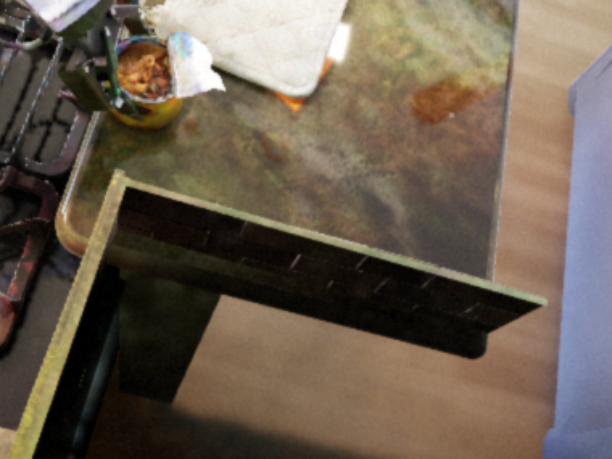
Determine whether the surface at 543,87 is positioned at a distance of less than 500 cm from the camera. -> Yes
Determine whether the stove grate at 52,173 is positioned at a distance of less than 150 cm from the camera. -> Yes
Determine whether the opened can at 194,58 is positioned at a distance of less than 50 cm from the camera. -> No
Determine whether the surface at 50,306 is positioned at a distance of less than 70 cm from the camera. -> No
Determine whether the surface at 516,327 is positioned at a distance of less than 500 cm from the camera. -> Yes
